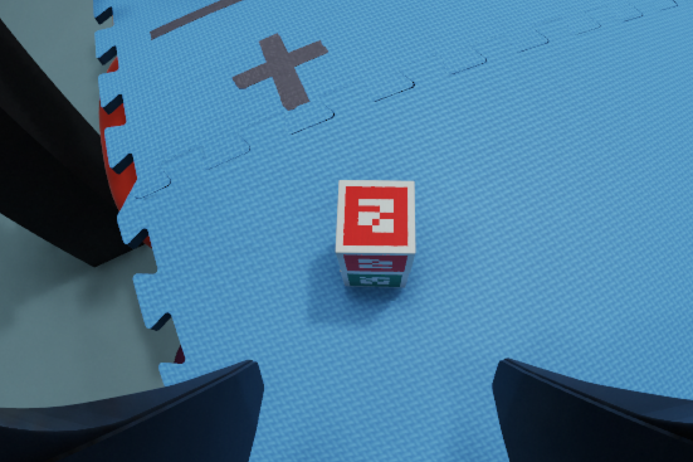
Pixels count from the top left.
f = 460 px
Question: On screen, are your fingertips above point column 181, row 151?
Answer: No

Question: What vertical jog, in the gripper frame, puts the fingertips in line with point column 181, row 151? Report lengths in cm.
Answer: Down 2.3 centimetres

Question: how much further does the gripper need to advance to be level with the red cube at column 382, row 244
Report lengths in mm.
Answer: ~79 millimetres

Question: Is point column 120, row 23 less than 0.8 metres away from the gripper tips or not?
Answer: Yes

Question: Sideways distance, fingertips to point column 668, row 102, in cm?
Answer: Right 22.3 centimetres

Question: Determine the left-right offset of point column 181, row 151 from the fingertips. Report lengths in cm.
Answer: Left 12.5 centimetres

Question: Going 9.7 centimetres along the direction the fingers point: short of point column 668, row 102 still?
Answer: Yes

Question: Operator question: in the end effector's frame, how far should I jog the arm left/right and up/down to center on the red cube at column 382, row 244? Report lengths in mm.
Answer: Right 3 millimetres; down 17 millimetres

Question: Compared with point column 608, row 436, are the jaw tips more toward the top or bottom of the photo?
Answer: Top

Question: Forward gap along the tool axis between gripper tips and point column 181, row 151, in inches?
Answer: ~7.2 inches

